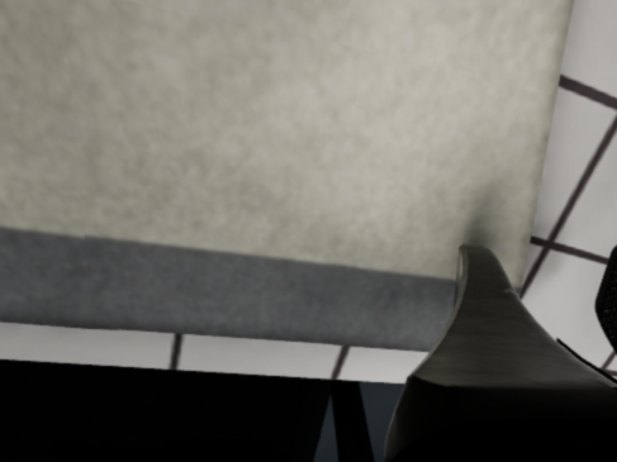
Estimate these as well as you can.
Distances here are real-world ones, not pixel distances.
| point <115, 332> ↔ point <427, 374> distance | 10.3 centimetres. |
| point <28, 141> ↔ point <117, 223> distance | 2.2 centimetres. |
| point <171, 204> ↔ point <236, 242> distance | 1.7 centimetres. |
